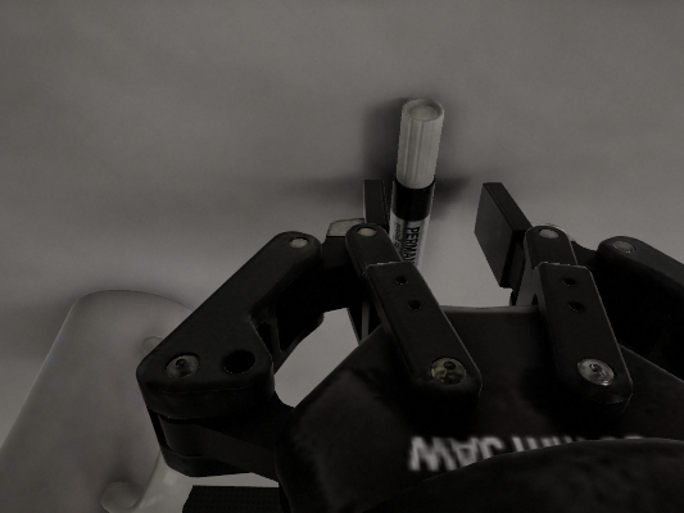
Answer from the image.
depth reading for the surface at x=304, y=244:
12.2 cm
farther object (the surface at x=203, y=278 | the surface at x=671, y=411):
The surface at x=203, y=278
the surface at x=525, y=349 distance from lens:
9.1 cm
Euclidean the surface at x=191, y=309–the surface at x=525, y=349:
20.0 cm
